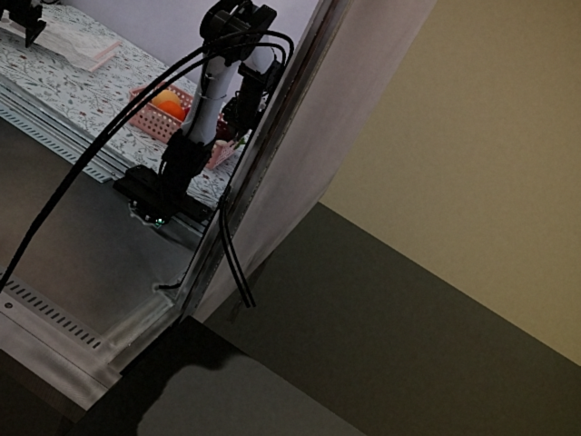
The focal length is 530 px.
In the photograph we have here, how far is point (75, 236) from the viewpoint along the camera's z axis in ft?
3.105

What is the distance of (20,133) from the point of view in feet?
3.719

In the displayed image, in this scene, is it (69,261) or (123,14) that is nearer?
(69,261)

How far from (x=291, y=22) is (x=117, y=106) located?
66.1 centimetres

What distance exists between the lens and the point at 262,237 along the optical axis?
114.9 centimetres

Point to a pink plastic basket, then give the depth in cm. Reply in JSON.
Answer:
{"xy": [135, 118], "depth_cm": 144.3}

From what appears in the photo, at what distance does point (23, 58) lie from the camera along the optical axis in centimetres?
143.5

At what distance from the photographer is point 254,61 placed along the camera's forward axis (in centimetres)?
114.5

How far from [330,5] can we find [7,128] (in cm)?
79.1

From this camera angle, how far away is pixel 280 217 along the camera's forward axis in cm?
120.8

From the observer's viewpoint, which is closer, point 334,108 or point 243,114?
point 334,108

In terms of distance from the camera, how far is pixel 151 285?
3.060 feet

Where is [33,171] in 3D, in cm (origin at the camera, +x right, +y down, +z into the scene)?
(-50.4, -9.2, 104.6)

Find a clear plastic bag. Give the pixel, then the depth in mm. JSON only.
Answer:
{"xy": [98, 46], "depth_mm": 1607}

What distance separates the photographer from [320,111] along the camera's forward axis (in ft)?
3.034

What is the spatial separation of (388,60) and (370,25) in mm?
472

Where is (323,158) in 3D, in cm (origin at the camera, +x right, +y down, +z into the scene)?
(8.1, -14.5, 130.4)

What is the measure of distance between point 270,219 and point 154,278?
0.269m

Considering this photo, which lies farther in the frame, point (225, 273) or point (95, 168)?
point (95, 168)
